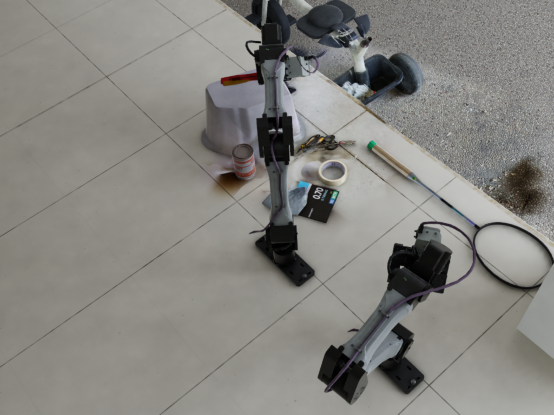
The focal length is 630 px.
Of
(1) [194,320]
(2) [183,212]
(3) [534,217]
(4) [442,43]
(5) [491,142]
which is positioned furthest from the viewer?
(4) [442,43]

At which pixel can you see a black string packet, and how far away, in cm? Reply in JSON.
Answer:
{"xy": [320, 207], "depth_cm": 196.9}

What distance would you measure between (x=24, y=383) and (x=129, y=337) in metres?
0.293

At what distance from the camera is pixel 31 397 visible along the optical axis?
166.7cm

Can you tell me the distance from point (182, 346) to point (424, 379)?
25.59 inches

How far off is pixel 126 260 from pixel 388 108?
52.21 inches

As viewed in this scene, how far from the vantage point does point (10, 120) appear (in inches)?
89.84

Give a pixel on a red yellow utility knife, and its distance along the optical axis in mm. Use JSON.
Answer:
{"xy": [226, 82], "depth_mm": 1956}

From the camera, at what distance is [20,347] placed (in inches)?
69.07

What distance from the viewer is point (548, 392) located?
1595 millimetres

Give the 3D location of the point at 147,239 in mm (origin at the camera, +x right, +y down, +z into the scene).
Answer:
(-397, 99, 1941)

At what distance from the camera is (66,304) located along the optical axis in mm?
1825

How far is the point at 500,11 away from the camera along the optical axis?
9.722ft

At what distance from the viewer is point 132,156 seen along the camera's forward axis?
2145 millimetres

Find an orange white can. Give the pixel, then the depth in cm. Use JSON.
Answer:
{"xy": [245, 171], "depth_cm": 202.2}

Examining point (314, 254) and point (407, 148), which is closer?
point (314, 254)

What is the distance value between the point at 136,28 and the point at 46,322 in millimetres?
1292

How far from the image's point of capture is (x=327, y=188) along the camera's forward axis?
6.591 feet

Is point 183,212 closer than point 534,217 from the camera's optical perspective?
Yes

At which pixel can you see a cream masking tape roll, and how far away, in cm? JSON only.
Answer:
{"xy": [330, 164], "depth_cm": 205.7}

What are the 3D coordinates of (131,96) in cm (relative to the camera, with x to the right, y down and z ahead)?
(-53.4, -40.7, 231.7)
